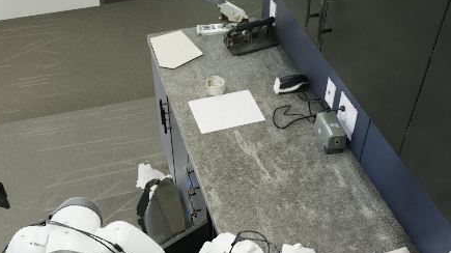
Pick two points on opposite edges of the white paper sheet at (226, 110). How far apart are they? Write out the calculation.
Physical size: about 27.9 cm
Edges: (194, 117), (256, 104)
Size in the image = sqrt((256 - 194)^2 + (117 - 104)^2) = 63 px
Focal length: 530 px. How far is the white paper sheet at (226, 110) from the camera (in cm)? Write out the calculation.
Distance = focal length * physical size / size in the image = 530 * 27.9 / 63 = 234.7 cm
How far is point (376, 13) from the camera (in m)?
1.150
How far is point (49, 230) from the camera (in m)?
1.184
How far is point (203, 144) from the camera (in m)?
2.181
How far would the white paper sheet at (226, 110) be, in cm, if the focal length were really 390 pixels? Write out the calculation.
Distance = focal length * physical size / size in the image = 390 * 27.9 / 63 = 172.7 cm
